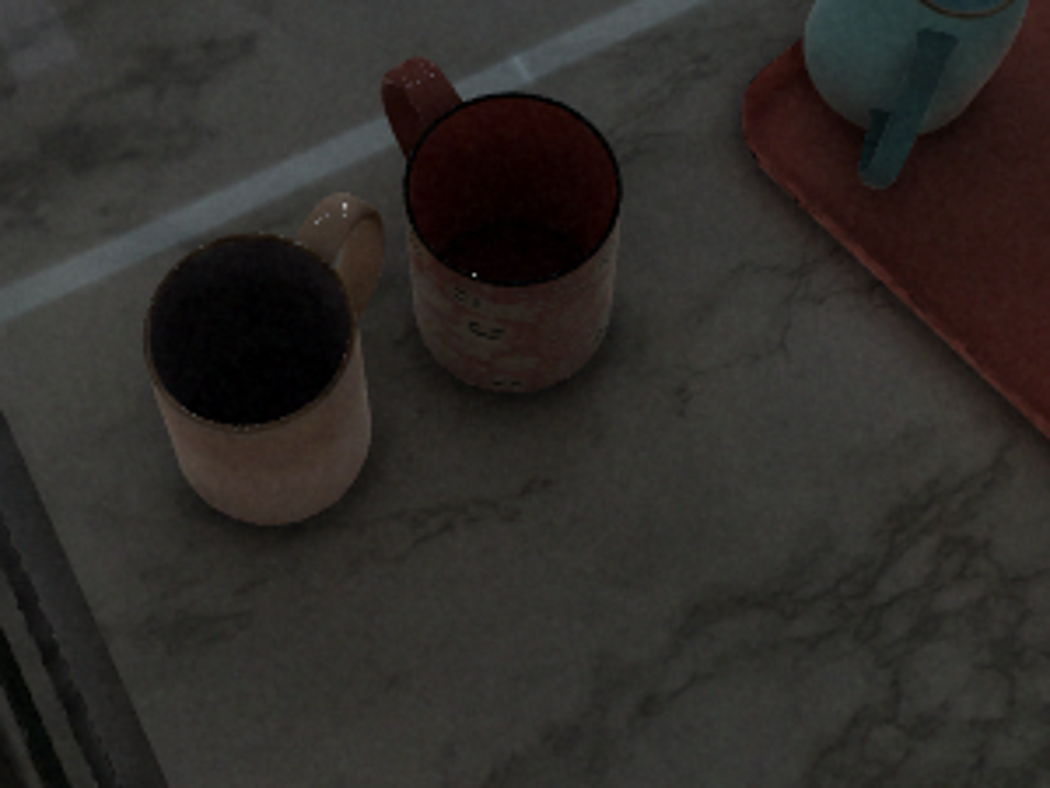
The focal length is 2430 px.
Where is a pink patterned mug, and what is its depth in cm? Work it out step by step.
Pixel: (505, 313)
Edges: (406, 234), (622, 201)
Apparent span = √((622 − 406)² + (234 − 201)²) = 219 px
Actual span ≈ 8.7 cm
Depth = focal length × actual span ÷ apparent span = 2430 × 8.7 ÷ 219 = 96.5 cm
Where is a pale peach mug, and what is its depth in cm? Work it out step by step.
Pixel: (250, 432)
Edges: (144, 346), (363, 363)
Apparent span = √((363 − 144)² + (363 − 346)²) = 220 px
Actual span ≈ 8.8 cm
Depth = focal length × actual span ÷ apparent span = 2430 × 8.8 ÷ 220 = 97.2 cm
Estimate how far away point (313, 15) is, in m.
1.161
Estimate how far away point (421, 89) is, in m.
1.005
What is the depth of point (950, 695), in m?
0.985
